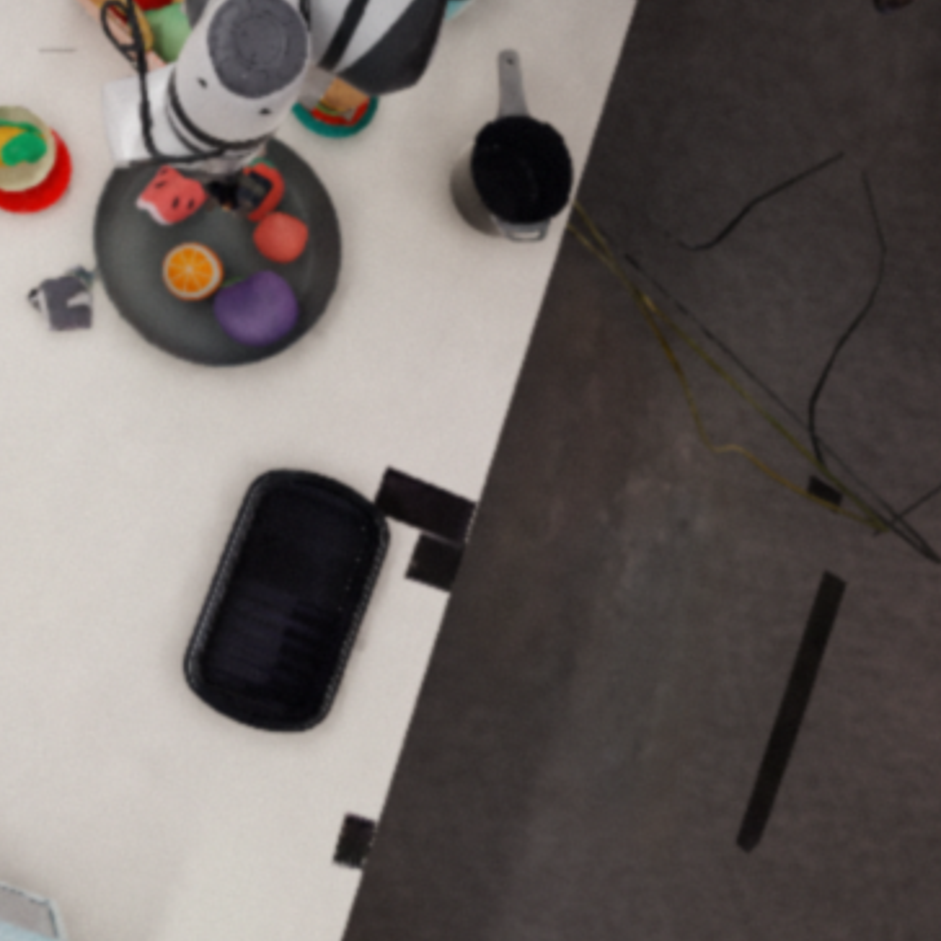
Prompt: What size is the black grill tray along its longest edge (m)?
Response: 0.25 m

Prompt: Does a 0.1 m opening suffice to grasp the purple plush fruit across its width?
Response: yes

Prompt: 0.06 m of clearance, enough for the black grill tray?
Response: no

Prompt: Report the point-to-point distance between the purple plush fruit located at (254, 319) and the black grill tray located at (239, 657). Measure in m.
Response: 0.33 m

